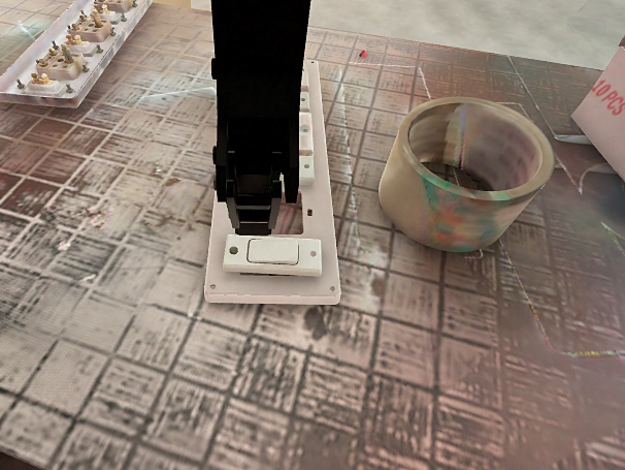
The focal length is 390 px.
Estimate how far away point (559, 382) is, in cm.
20.3
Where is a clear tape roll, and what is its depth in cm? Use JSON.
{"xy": [465, 223], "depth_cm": 22.9}
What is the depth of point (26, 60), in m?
0.372
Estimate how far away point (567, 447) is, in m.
0.185
